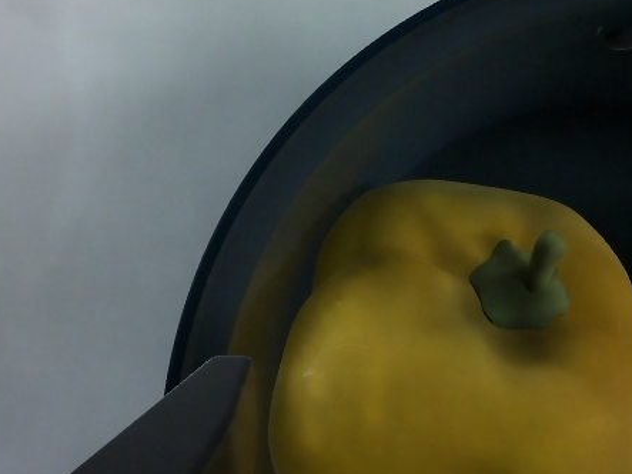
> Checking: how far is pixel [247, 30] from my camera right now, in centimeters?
Looks like 21.9 centimeters.
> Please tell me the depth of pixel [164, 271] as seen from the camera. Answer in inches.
Depth: 8.6 inches.
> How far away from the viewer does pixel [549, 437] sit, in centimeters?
Approximately 11.8 centimeters.
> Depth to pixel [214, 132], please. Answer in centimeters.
Roughly 21.9 centimeters.
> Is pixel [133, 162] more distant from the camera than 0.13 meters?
yes
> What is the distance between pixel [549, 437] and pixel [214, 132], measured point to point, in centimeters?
Close to 13.5 centimeters.
